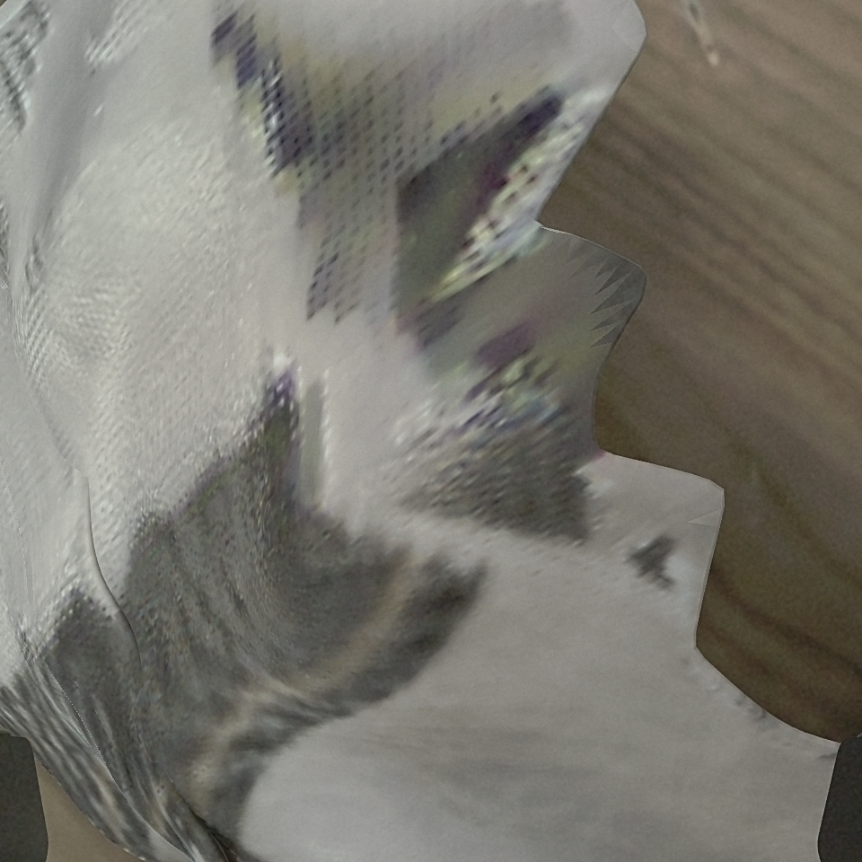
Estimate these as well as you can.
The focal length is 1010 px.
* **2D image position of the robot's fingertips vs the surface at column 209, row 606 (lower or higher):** Lower.
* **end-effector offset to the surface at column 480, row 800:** Right: 1 cm / down: 5 cm / forward: 5 cm.
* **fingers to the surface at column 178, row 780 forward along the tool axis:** 6 cm.
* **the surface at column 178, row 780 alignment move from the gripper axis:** Left: 3 cm / down: 5 cm.
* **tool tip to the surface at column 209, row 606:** 7 cm.
